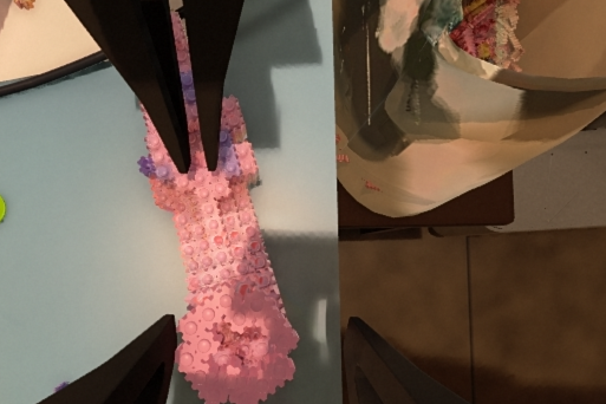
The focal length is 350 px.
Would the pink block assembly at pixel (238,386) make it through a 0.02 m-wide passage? nope
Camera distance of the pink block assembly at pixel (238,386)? 11.5 cm
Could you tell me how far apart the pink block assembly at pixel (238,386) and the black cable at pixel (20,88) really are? 19.4 cm
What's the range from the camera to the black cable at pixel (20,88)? 19.0 cm
